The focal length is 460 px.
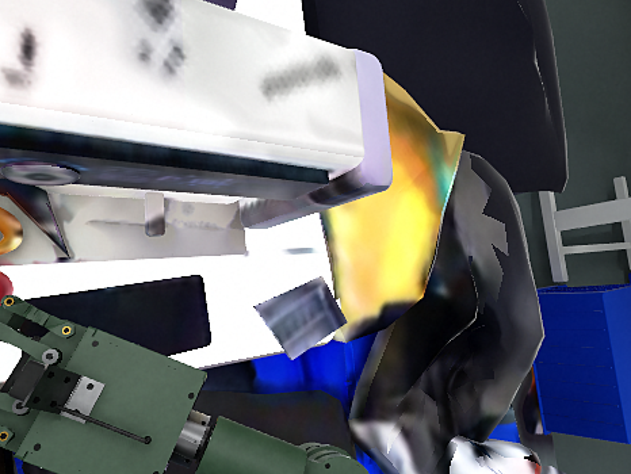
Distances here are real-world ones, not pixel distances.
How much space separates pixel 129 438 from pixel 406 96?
0.589m

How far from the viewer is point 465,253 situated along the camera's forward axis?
3.035 feet

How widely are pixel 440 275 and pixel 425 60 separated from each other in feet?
2.113

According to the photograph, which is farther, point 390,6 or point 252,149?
point 390,6

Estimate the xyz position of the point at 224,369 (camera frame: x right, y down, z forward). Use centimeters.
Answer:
(-14.6, 21.1, 73.4)

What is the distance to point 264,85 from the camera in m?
0.306

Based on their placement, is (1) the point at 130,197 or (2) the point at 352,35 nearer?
(1) the point at 130,197

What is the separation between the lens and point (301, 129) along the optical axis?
0.319m

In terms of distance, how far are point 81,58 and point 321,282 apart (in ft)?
1.316

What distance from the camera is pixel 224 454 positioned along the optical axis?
0.325 metres

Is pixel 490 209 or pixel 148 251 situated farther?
pixel 490 209

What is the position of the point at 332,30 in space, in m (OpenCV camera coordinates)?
(0.041, -0.494, 1.087)

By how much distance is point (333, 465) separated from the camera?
34.9 centimetres

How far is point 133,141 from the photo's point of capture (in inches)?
10.55

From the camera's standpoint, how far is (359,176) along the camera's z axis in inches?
14.48

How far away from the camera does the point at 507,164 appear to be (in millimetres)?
1401

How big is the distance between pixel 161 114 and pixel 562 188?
1753 millimetres

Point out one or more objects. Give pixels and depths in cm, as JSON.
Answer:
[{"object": "grey packet", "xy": [314, 320], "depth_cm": 57.3}, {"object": "white sewing machine", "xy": [84, 68], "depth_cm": 24.0}]
